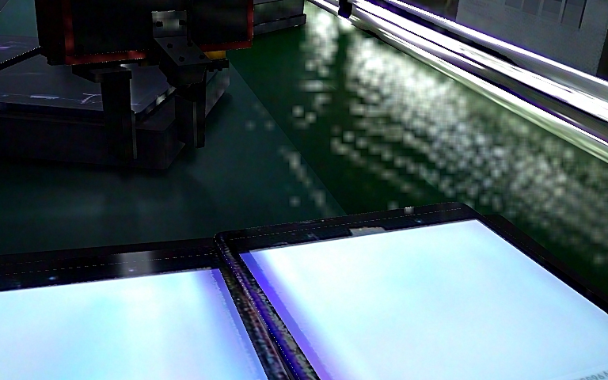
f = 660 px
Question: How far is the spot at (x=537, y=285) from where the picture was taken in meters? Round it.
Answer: 0.33m

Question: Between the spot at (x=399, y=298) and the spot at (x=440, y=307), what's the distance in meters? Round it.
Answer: 0.02m

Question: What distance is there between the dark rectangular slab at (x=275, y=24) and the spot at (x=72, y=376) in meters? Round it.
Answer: 0.96m

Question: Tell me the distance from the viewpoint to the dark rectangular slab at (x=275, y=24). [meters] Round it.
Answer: 1.14m

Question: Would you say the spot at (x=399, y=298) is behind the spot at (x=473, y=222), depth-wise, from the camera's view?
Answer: No

